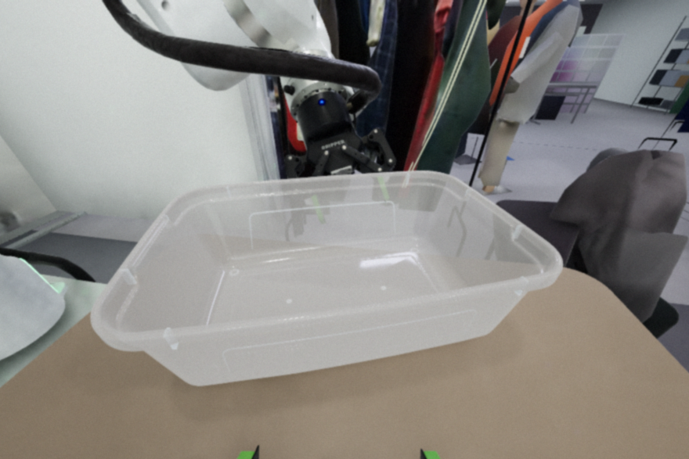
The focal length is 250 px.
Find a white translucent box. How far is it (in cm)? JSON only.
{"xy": [214, 245], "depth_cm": 31.9}
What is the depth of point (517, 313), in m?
0.281
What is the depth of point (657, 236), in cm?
76.6
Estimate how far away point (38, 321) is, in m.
0.376
